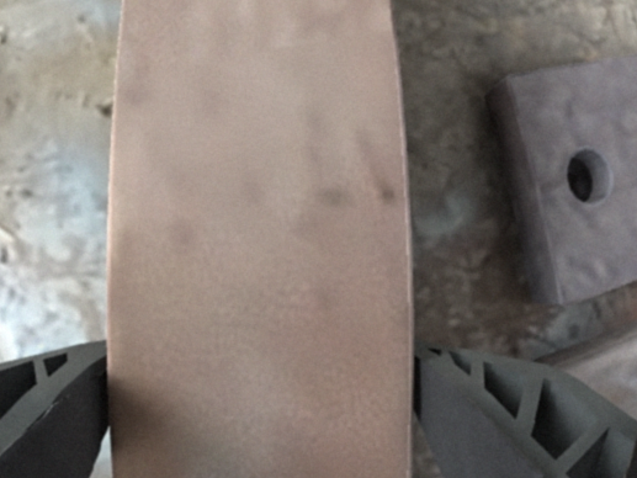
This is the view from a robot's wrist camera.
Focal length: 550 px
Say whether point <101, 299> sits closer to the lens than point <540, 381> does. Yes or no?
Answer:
no
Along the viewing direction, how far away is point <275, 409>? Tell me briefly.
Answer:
The camera is 99 mm from point <275, 409>.
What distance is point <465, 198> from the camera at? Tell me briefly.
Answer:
Its depth is about 166 mm.
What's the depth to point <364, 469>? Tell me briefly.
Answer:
About 100 mm.
